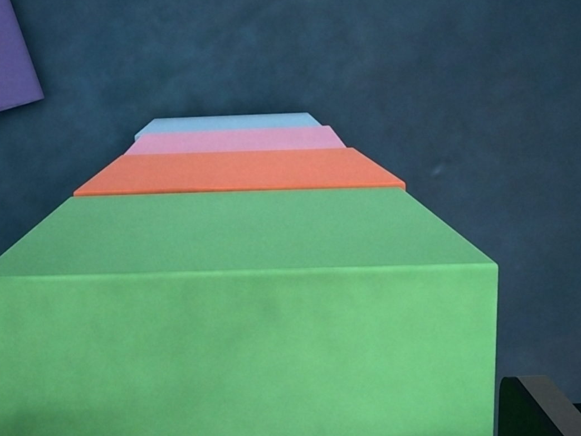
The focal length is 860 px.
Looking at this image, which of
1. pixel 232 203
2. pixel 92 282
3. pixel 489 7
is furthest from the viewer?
pixel 489 7

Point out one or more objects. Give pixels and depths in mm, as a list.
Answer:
- orange cube (171, 177): 200 mm

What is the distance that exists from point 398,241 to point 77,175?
0.916 feet

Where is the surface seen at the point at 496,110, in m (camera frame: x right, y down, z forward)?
(0.093, -0.048, 0.389)

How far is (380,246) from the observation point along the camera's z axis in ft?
0.42

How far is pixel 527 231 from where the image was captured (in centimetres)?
40.1

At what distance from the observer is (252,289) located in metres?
0.12

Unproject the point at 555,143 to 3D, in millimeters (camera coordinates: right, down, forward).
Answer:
(121, -34, 393)

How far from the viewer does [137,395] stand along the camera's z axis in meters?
0.12

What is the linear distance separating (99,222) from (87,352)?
39 millimetres

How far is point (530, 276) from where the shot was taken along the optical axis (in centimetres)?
40.5

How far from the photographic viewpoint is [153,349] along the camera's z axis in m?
0.12

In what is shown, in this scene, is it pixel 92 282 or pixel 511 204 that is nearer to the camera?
pixel 92 282

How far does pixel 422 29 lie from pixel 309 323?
0.29m

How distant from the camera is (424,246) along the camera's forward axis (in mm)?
127

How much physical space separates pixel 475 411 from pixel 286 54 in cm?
27.8

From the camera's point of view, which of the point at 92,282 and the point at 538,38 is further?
the point at 538,38

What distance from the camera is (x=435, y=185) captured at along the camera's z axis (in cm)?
39.4
